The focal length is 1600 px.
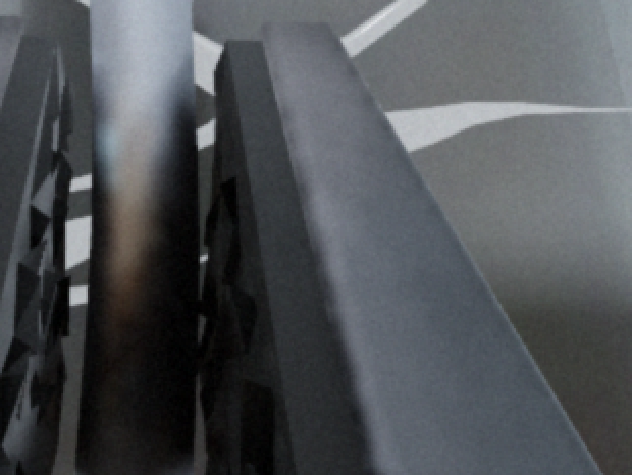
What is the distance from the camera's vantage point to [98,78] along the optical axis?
0.090 meters

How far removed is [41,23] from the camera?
110 millimetres

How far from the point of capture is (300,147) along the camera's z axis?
70mm

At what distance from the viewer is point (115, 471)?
0.087 meters

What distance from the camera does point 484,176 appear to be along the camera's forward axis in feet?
0.393

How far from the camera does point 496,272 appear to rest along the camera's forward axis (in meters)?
0.120

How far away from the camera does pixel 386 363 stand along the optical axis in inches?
1.99

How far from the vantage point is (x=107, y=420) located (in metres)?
0.087

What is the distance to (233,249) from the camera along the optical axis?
0.224 ft

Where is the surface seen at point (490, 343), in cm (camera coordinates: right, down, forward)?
(0.6, 0.3, 5.3)
